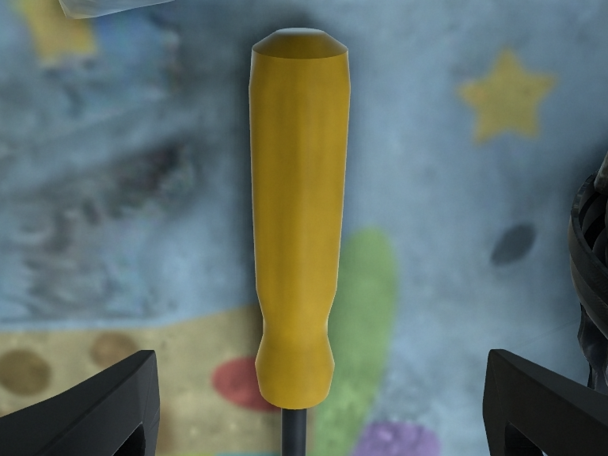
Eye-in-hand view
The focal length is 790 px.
sensor-to-surface at (x=130, y=378) distance (centimeters) = 12
closer to viewer the surface at (x=448, y=400) vs the yellow screwdriver seen at (x=294, y=87) = yellow screwdriver seen at (x=294, y=87)
distance from camera to the surface at (x=185, y=234) (centimeters) = 18
estimated depth of the surface at (x=190, y=20) (centimeters) = 16
the surface at (x=424, y=223) observed depth (centimeters) = 18
the surface at (x=566, y=122) depth from viewpoint (centimeters) = 18
the surface at (x=47, y=74) z-depth (centimeters) = 17
